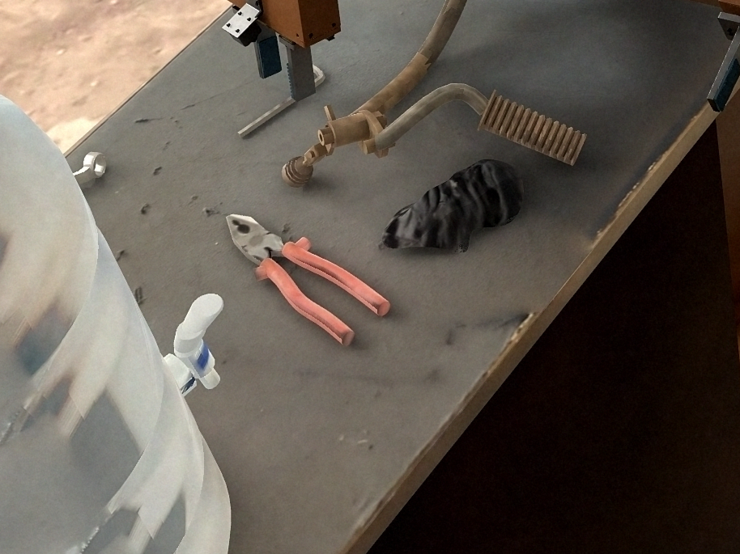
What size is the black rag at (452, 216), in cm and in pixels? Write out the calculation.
True size ≈ 12.4 cm
Opposite edges: (406, 247), (519, 173)
Size in the image = √((519 − 406)² + (247 − 173)²) = 135 px
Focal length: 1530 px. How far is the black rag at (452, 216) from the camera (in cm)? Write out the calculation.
Distance = focal length × true size / size in the image = 1530 × 12.4 / 135 = 140.5 cm
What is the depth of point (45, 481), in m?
0.942
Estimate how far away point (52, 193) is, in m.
0.917
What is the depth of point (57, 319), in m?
0.911
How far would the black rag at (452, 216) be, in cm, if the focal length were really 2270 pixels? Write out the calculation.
Distance = focal length × true size / size in the image = 2270 × 12.4 / 135 = 208.5 cm
